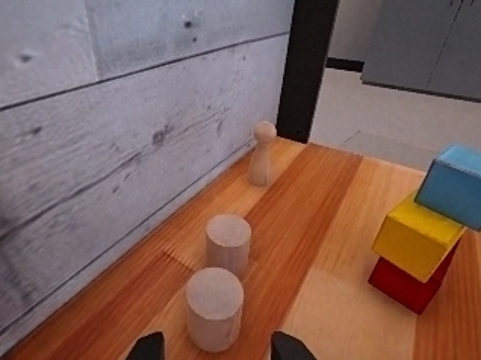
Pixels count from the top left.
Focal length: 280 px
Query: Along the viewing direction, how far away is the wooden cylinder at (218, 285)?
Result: 14.8cm
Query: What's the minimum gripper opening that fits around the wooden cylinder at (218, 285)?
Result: 2.7cm
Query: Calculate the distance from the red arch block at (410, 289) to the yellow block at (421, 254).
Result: 3.2cm
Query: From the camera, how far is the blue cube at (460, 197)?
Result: 14.1cm
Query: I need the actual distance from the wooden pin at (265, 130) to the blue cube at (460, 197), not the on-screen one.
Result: 13.3cm
